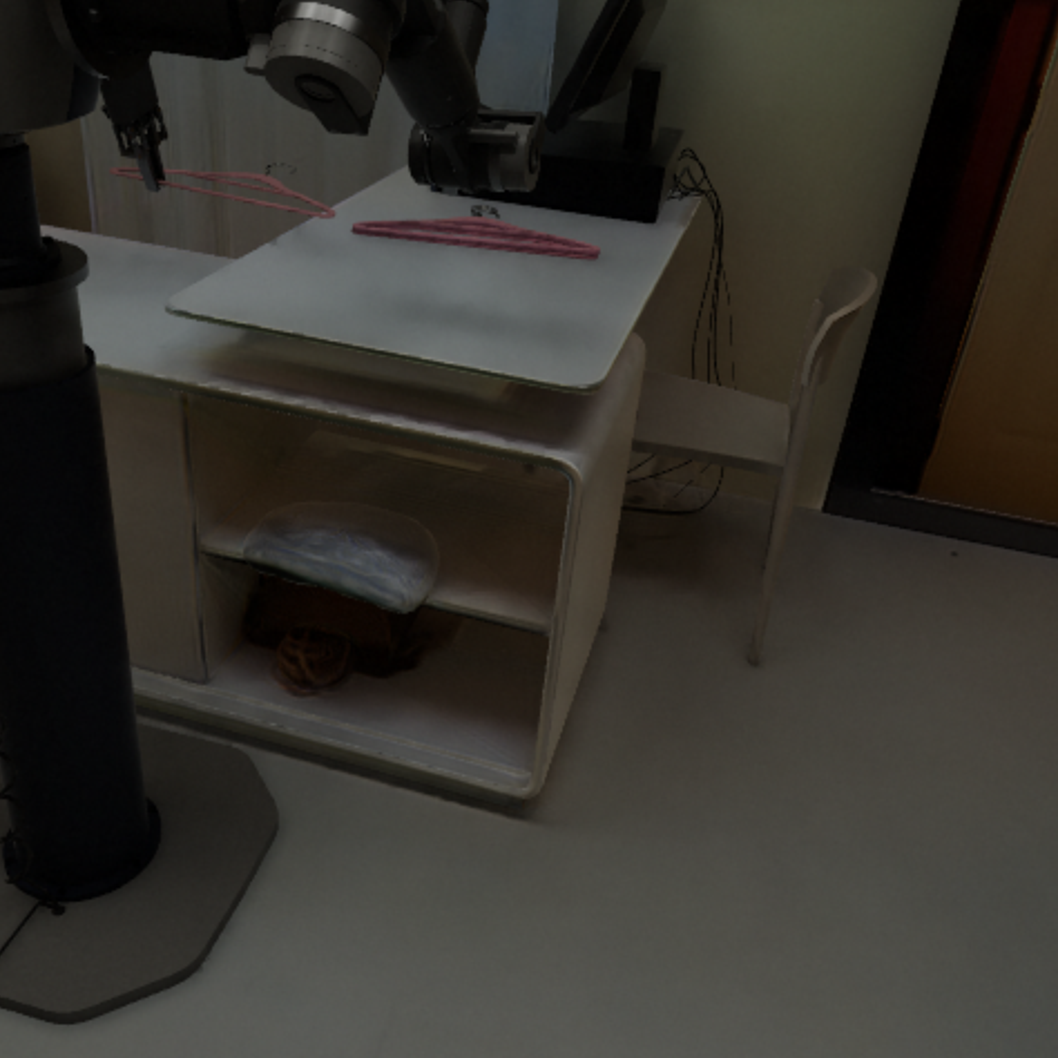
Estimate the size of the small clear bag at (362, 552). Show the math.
Physical size ≈ 29.0 cm
Edge pixels: (259, 522), (437, 574)
Size in pixels = √((437 − 259)² + (574 − 522)²) = 185 px
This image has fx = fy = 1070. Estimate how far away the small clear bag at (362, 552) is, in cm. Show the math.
Depth = focal length × physical size ÷ size in pixels = 1070 × 29.0 ÷ 185 = 167.7 cm
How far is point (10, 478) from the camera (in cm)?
114.7
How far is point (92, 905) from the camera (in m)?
1.45
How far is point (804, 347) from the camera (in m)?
2.08
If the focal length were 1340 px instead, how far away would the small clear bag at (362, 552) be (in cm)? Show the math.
Depth = focal length × physical size ÷ size in pixels = 1340 × 29.0 ÷ 185 = 210.1 cm
